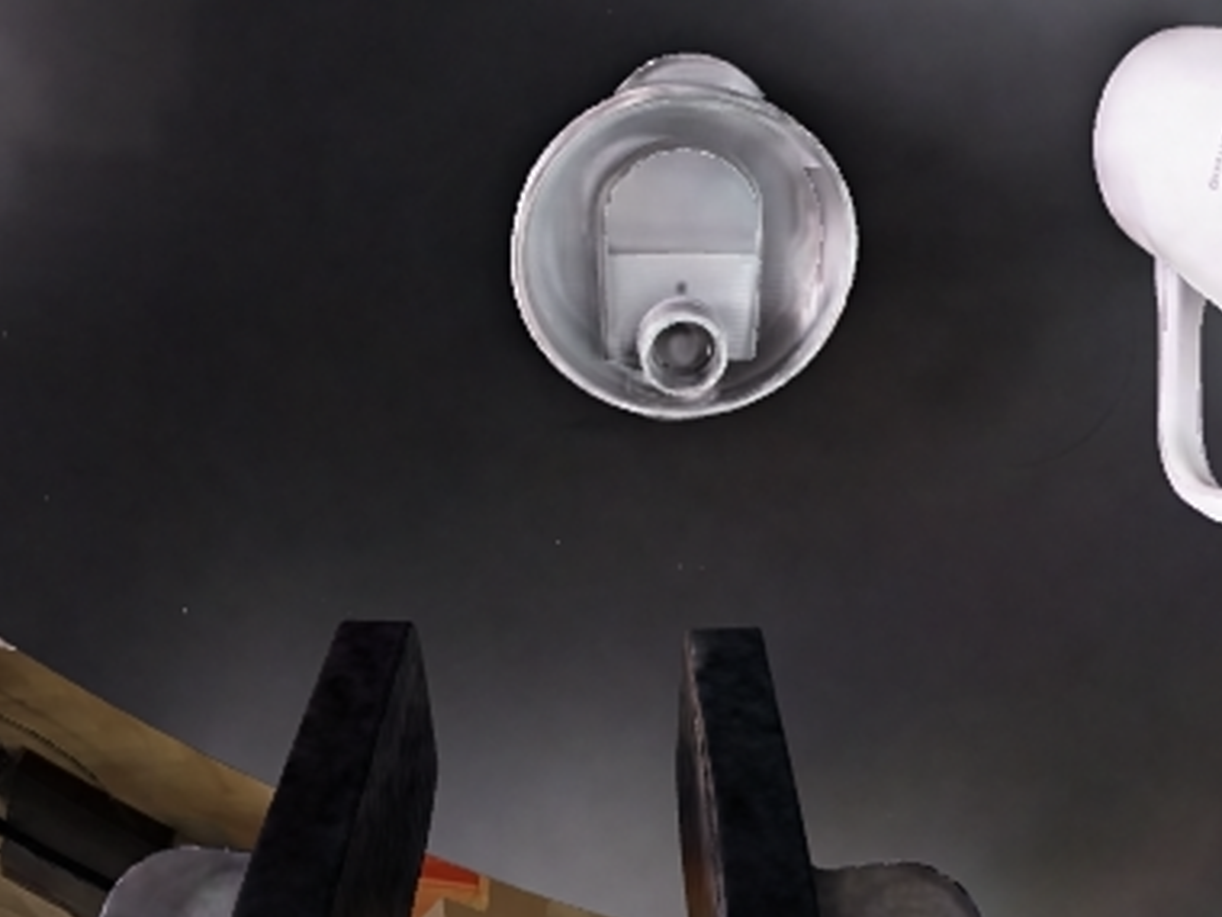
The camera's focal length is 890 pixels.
Quick check: width of the cup lid at (x=734, y=249)? Tell me briefly. The cup lid at (x=734, y=249) is approximately 0.087 m in width.
Please report the distance between the lens and the cup lid at (x=734, y=249). Tell me briefly. Looking through the camera, the cup lid at (x=734, y=249) is about 0.225 m away.
